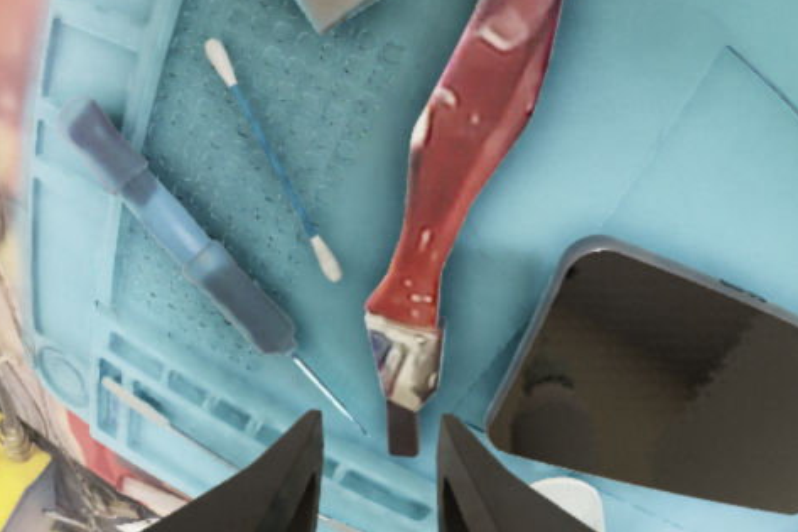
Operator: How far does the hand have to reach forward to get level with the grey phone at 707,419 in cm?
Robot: 1.1 centimeters
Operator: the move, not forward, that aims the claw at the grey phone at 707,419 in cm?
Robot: right: 10.1 centimeters, then down: 1.0 centimeters
